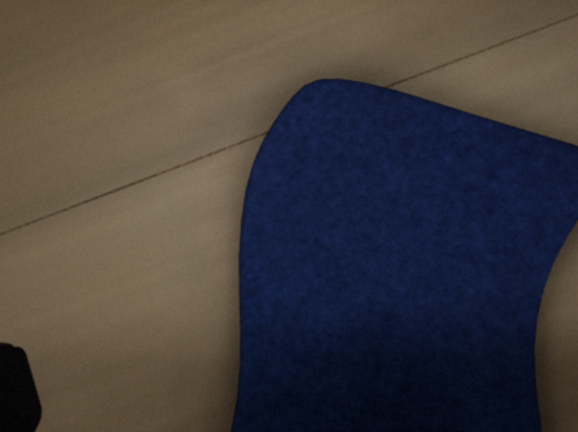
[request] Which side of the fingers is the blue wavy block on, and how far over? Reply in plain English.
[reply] Lining my fingers up with the blue wavy block takes a sideways move of 0.012 m to the right.
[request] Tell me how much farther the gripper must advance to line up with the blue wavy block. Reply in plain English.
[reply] The along-axis distance from the fingertips to the blue wavy block works out to 0.052 m.
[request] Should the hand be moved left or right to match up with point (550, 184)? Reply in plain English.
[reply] Relative to the end effector, point (550, 184) falls on the right.
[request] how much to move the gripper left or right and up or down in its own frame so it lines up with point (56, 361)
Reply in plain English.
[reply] Aligning the claw with point (56, 361) in the gripper's own frame takes 0.067 m to the left and 0.054 m down.
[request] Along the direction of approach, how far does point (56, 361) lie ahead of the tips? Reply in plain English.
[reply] The gripper's remaining advance to be level with point (56, 361) is 0.062 m.
